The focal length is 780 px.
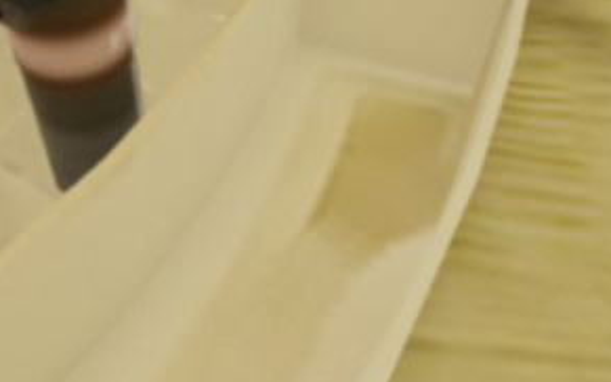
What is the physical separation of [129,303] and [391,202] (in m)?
0.06

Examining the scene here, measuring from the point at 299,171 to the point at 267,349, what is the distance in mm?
42

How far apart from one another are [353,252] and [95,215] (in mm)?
59

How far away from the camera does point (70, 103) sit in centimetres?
11.2

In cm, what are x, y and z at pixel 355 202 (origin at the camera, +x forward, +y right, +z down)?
(16.4, 1.0, 0.2)

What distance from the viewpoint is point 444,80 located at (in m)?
0.19

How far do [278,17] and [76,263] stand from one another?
7.1 cm

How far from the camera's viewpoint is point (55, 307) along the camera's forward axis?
0.12 m

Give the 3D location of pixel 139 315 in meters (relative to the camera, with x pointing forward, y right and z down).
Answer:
(0.142, -0.030, 0.022)

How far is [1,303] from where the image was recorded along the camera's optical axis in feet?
0.34

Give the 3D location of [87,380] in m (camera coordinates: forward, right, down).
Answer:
(0.134, -0.037, 0.032)

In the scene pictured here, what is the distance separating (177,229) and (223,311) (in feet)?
0.06

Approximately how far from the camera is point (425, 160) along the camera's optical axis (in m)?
0.17

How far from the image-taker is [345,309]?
0.15m

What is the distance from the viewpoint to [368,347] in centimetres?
14.4

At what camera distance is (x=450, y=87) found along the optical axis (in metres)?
0.19

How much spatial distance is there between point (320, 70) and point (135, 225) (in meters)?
0.08

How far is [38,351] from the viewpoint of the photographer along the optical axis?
11.9 cm
